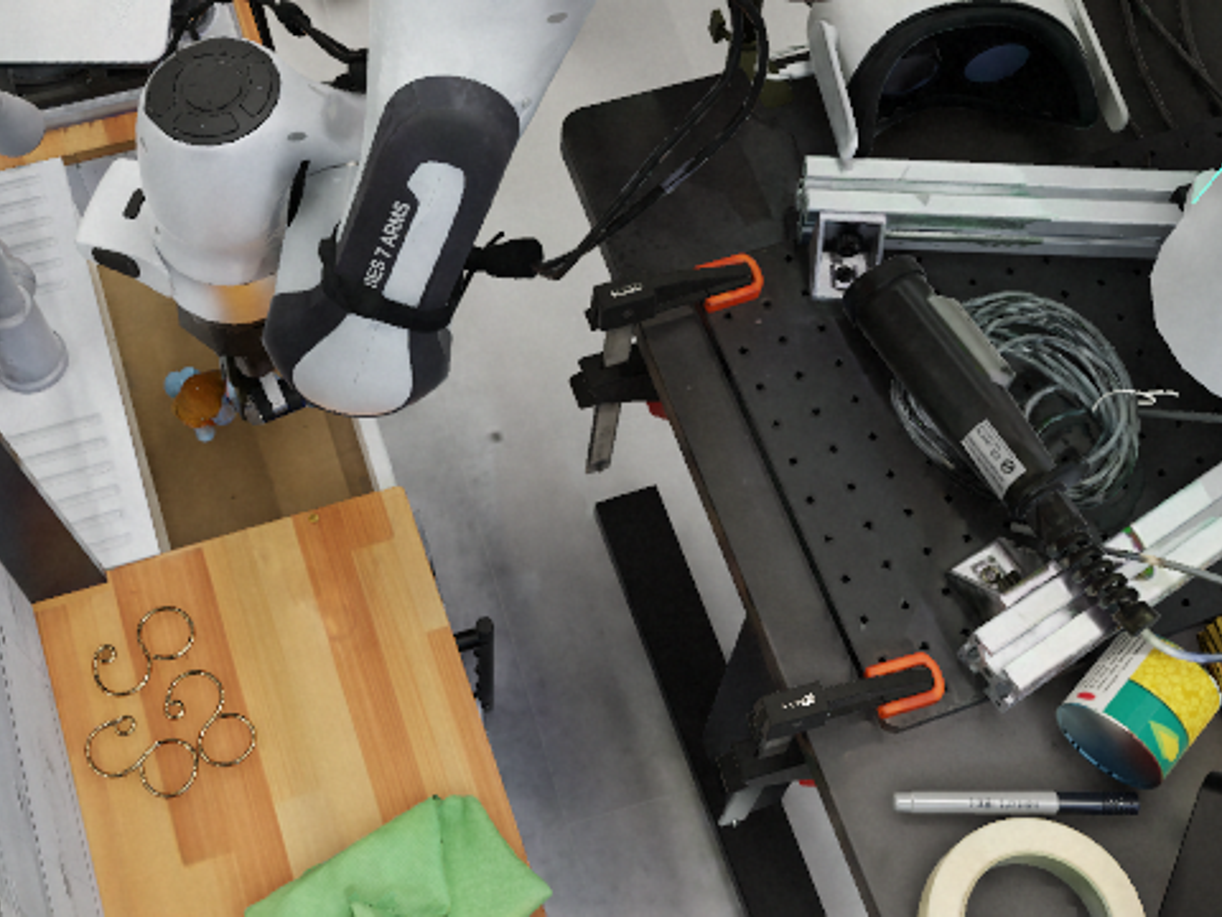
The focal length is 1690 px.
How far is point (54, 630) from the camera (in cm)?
107.5
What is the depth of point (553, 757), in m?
1.65
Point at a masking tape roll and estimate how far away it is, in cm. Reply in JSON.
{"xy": [1085, 857], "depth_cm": 87.5}
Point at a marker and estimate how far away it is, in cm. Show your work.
Location: (961, 801)
Opposite edges: (891, 803), (1140, 803)
Apparent size = 1140 - 891 = 249 px
Actual size: about 13.4 cm
Distance from the camera = focal length * actual size / apparent size = 1690 * 13.4 / 249 = 90.9 cm
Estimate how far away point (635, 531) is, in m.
1.71
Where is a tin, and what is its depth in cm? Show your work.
Location: (1121, 696)
Opposite edges: (1090, 670), (1188, 748)
Apparent size = sqrt((1188 - 1090)^2 + (748 - 670)^2) = 125 px
Actual size: about 6.3 cm
Distance from the camera = focal length * actual size / apparent size = 1690 * 6.3 / 125 = 85.2 cm
